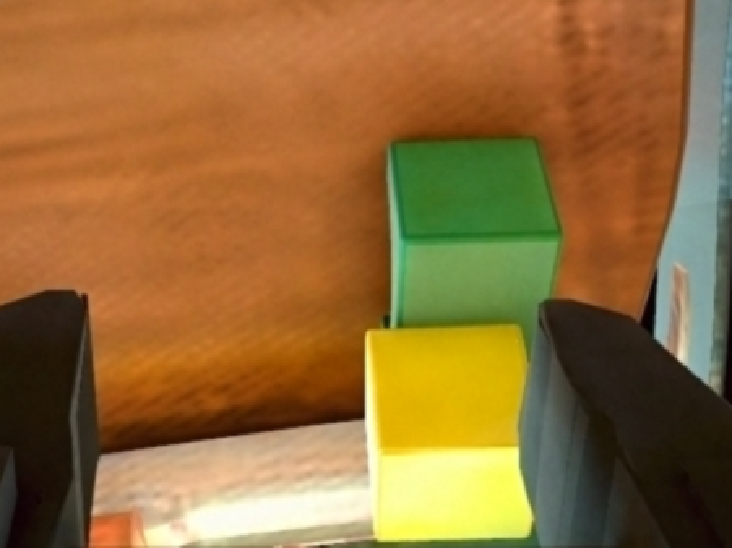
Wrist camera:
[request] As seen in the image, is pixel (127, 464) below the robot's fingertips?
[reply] Yes.
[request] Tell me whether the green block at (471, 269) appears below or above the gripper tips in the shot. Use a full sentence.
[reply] The green block at (471, 269) appears above the gripper tips in the shot.
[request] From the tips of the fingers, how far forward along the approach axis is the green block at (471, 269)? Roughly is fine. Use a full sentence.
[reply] The axial distance from the jaws to the green block at (471, 269) is 3 inches.
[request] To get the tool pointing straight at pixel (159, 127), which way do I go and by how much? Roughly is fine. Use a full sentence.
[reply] The planar move that aligns the end effector with pixel (159, 127) is 1 inch left and 0 inches up.
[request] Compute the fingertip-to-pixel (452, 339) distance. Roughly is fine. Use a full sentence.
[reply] Right now, pixel (452, 339) is 3 inches from the gripper tips.
